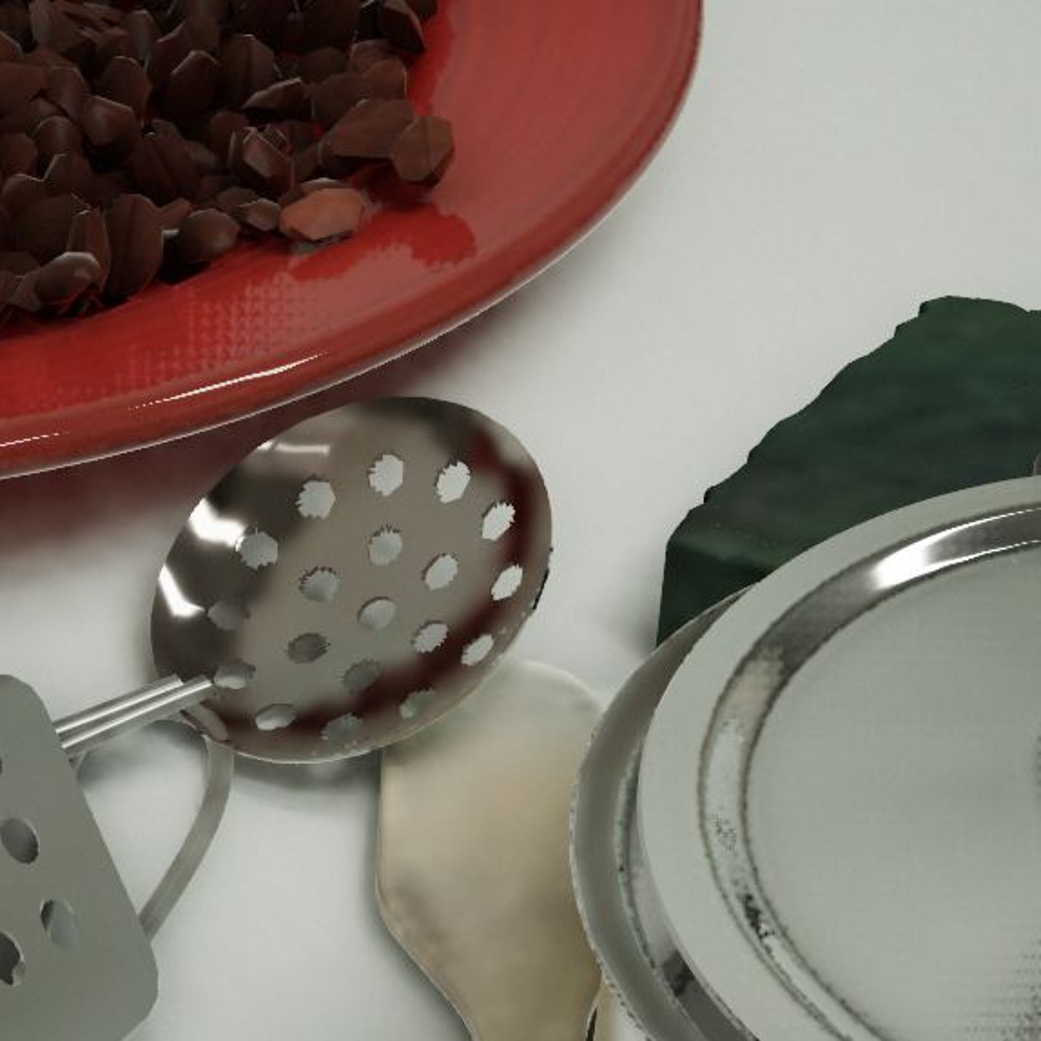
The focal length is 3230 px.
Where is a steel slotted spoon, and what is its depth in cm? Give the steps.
Pixel: (269, 641)
Edges: (237, 754), (467, 406)
Size in pixels = sqrt((467 - 237)^2 + (754 - 406)^2) = 417 px
True size ≈ 4.6 cm
Distance = focal length * true size / size in pixels = 3230 * 4.6 / 417 = 35.6 cm
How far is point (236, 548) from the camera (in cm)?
35.6
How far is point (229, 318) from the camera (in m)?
0.37
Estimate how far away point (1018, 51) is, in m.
0.47
